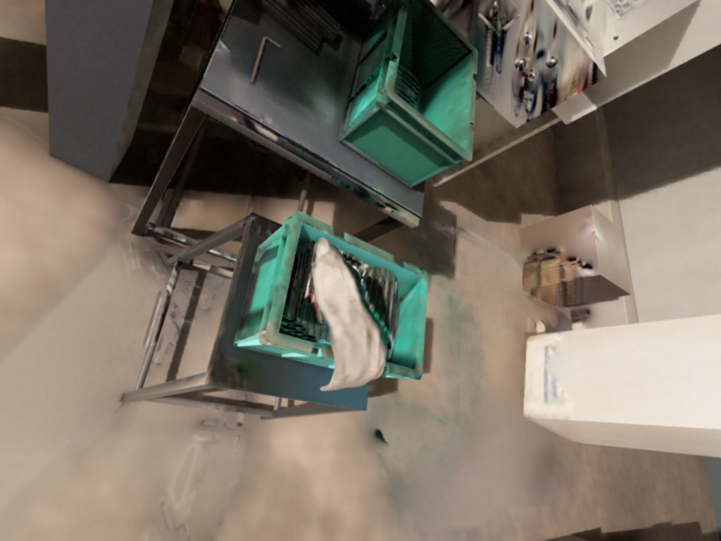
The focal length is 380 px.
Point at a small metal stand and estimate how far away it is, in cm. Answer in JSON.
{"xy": [238, 372], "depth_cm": 62.4}
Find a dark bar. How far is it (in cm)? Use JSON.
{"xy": [294, 30], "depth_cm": 68.1}
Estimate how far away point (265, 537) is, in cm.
110.7
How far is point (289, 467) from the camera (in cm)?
119.7
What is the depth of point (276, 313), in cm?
52.1
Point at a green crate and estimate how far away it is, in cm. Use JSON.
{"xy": [439, 70], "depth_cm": 83.3}
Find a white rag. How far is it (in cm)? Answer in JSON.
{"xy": [354, 341], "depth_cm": 56.9}
